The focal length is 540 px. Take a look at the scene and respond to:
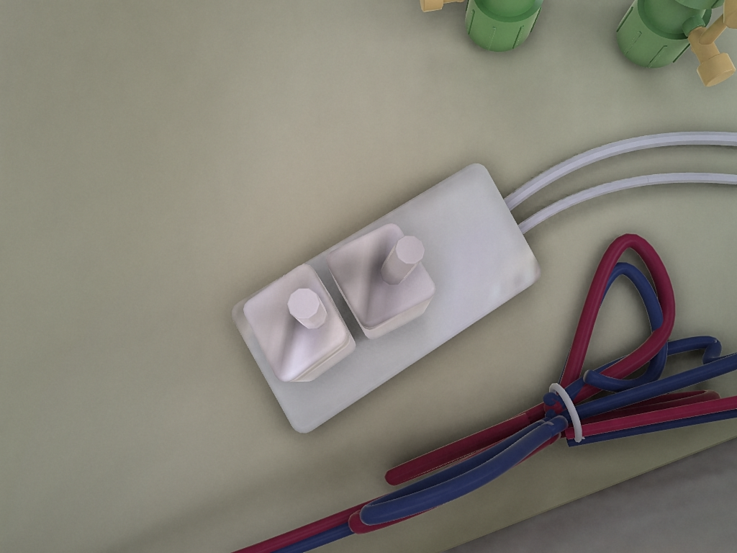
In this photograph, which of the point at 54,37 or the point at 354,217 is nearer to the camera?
the point at 354,217

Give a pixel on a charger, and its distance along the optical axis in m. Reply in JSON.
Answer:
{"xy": [284, 333], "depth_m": 0.146}

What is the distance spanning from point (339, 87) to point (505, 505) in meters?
0.185

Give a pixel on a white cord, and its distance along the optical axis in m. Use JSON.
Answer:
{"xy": [552, 176], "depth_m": 0.222}

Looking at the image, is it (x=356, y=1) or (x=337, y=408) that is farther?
(x=356, y=1)

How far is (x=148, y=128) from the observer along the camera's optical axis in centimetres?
23.7

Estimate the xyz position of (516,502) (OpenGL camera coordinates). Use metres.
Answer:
(0.056, -0.085, -0.204)

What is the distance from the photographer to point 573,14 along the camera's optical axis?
0.242 metres

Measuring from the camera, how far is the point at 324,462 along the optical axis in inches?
8.21

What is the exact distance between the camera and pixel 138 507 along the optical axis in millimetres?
207

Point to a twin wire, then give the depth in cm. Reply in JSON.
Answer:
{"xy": [609, 427], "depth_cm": 17.9}

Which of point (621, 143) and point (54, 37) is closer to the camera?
point (621, 143)

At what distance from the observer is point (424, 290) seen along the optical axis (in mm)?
151

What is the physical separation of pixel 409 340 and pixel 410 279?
0.050 metres

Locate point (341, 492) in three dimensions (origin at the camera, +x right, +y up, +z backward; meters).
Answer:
(-0.010, -0.083, -0.206)

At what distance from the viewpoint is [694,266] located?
21.9 centimetres

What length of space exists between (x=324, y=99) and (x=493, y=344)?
128 millimetres

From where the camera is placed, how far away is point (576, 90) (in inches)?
9.26

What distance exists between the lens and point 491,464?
0.152m

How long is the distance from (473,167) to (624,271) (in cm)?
7.3
